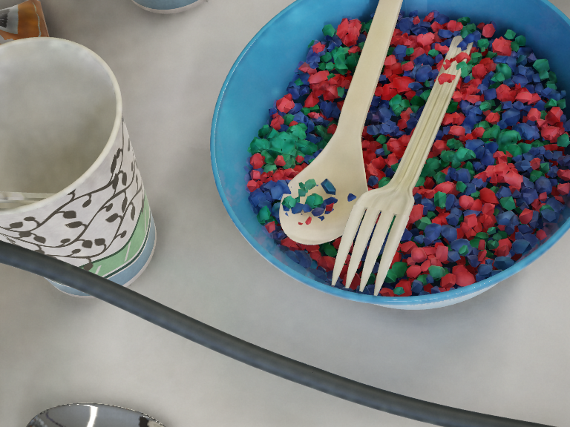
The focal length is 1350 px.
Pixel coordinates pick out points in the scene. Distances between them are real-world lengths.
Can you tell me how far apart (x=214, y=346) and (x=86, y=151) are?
0.545ft

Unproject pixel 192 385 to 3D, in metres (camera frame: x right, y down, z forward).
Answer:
(-0.042, 0.079, 0.619)

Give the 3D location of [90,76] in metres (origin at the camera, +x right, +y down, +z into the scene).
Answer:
(-0.086, -0.061, 0.596)

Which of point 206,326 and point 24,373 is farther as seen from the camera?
point 24,373

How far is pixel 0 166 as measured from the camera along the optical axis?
0.630 m

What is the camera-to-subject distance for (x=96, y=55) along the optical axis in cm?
57.7

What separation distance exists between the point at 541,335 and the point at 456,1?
162 millimetres

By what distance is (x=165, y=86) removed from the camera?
0.706 meters

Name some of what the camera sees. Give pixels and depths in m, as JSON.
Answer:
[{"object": "beige fork", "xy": [409, 167], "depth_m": 0.591}, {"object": "beige utensil", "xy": [334, 167], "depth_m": 0.613}, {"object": "dark power cord", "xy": [350, 387], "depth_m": 0.527}]

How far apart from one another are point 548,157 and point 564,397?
106 mm

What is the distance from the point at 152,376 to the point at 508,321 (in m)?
0.166

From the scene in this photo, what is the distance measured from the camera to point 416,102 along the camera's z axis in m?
0.629

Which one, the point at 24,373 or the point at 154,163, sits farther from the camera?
the point at 154,163

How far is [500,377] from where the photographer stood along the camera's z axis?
59.4cm

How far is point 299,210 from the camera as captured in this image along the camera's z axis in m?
0.603

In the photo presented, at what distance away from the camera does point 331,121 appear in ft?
2.120

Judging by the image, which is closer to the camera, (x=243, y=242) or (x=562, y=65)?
(x=562, y=65)

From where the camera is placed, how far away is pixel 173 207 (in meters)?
0.669
